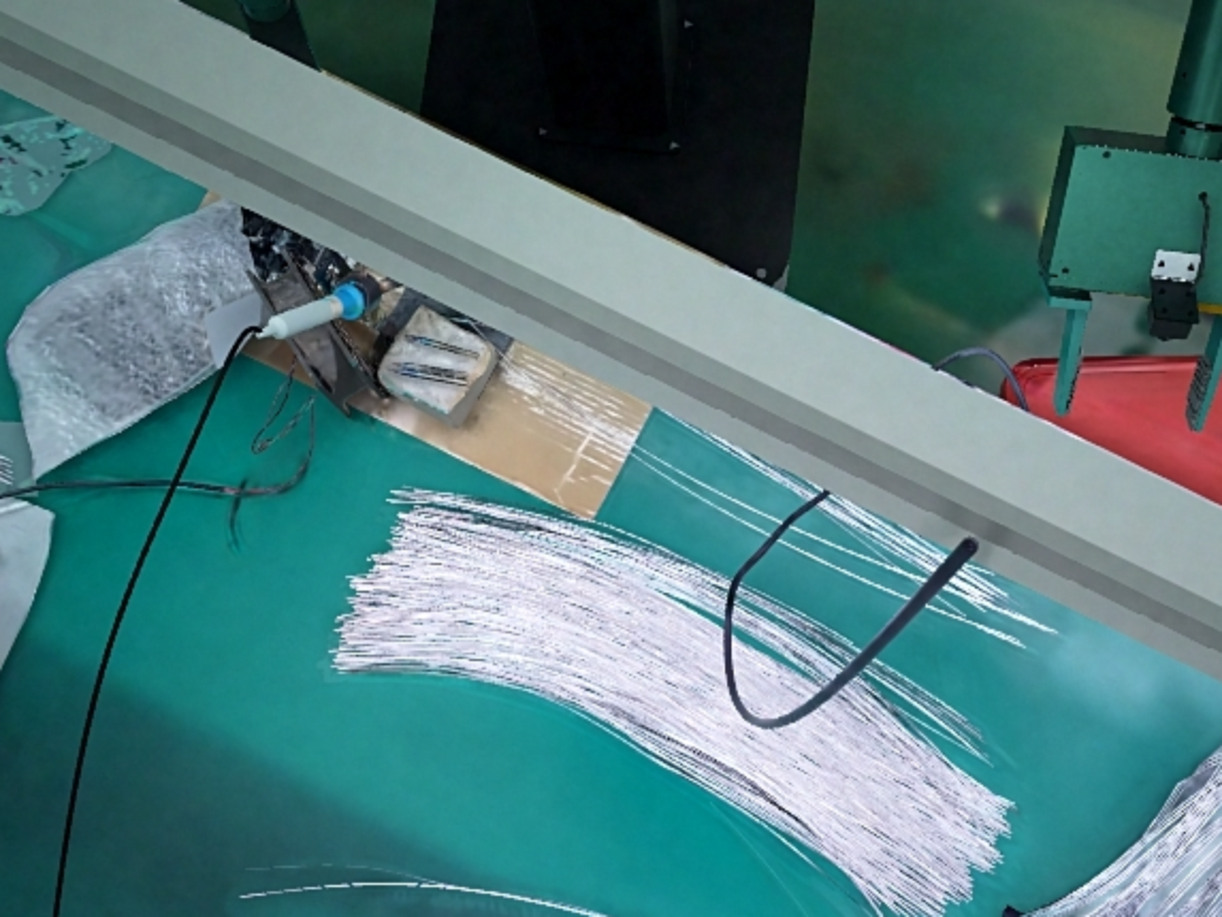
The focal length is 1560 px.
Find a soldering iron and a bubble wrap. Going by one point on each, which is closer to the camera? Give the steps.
Soldering iron: pixel (361, 286), depth ~ 123.7 cm
Bubble wrap: pixel (71, 393), depth ~ 139.8 cm
Depths: 123.7 < 139.8
Answer: soldering iron
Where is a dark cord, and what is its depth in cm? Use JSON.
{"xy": [796, 715], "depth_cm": 88.4}
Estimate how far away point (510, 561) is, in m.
1.391
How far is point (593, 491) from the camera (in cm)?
141.9
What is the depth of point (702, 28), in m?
1.929
